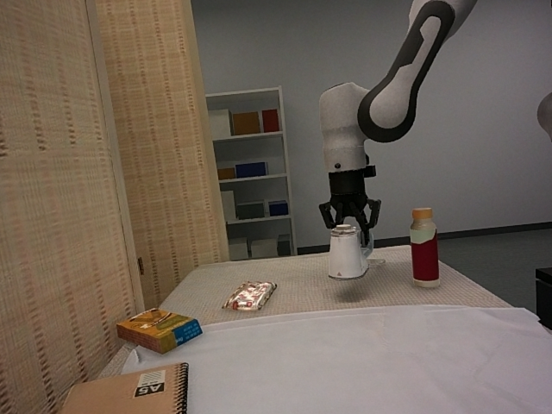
depth of the yellow box at (147, 328)
Give it in cm. 65.5
Which is at less depth: the white garment steamer at (342, 265) or the surface at (422, 43)? surface at (422, 43)
depth from camera for the surface at (445, 285)
Give it in cm. 78.7
which of the surface at (113, 384) and the red bottle at (425, 239) does the camera see from farther away red bottle at (425, 239)
The surface at (14, 256) or the silver foil packet at (260, 291), farther from camera? silver foil packet at (260, 291)
